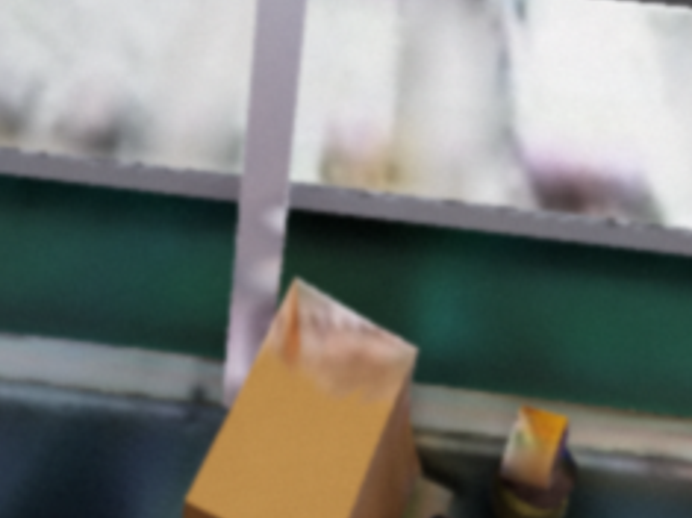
point-to-point distance pixel column 605, row 310–pixel column 637, row 266 (meters):
0.06
pixel column 443, row 210 depth estimate (meters):
4.41
the carton @ column 301, row 425 z-depth (meters):
4.40
pixel column 381, row 434 camera depth (meters):
4.40
measured depth of pixel column 175, row 339 (meters):
4.75
pixel column 593, row 398 to the carton @ column 301, row 425 straight line (meters):
0.44
direct distance pixel column 443, row 210–pixel column 175, row 339 (meters):
0.44
